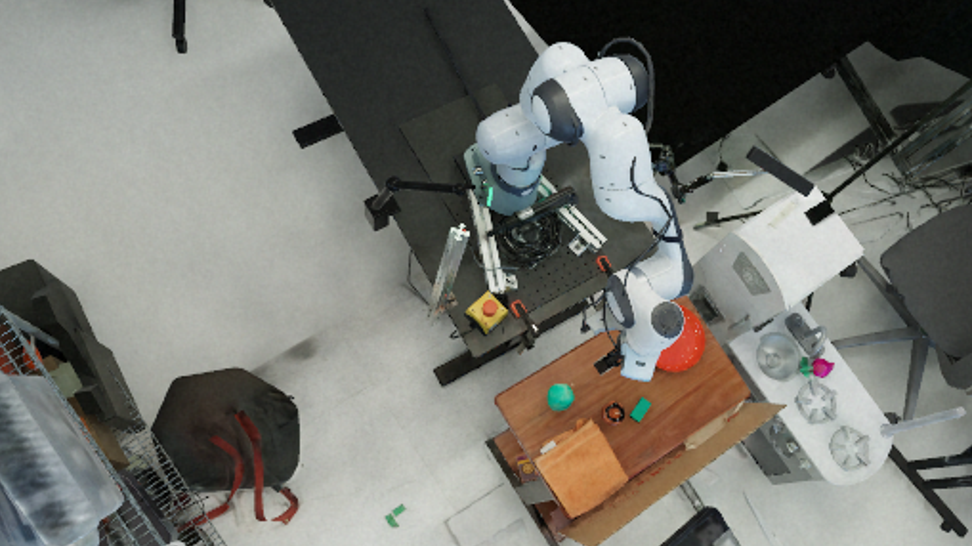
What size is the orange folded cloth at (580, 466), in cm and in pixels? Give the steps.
Physical size ≈ 19.3 cm
Edges: (559, 433), (603, 501)
Size in pixels = √((603 − 559)² + (501 − 433)²) = 81 px
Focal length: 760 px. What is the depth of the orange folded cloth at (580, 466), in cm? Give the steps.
Distance from the camera = focal length × physical size ÷ size in pixels = 760 × 19.3 ÷ 81 = 181.1 cm
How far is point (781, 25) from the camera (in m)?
2.409
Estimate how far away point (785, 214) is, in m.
2.095
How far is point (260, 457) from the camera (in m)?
2.288
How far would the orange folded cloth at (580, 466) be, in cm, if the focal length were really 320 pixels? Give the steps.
Distance from the camera = focal length × physical size ÷ size in pixels = 320 × 19.3 ÷ 81 = 76.2 cm
